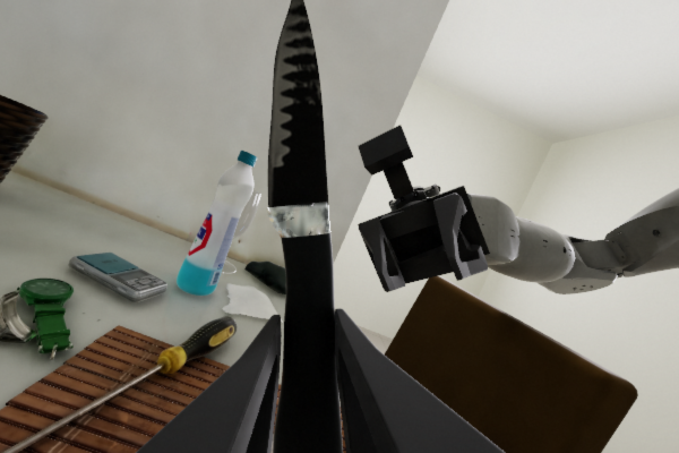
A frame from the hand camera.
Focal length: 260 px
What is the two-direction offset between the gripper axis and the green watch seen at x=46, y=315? 26.7 centimetres to the left / 11.1 centimetres down
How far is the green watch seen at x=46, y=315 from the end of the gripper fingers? 32.0 centimetres
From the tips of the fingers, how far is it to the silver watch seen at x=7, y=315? 30.2 centimetres
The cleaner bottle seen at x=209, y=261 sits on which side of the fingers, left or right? left
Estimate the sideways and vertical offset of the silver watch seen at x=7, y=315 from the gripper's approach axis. 26.7 centimetres to the left / 8.7 centimetres down
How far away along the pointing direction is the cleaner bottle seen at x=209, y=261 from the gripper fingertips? 30.9 centimetres
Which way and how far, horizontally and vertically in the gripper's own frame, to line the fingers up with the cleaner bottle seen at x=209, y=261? 16.6 centimetres to the left / 15.5 centimetres down
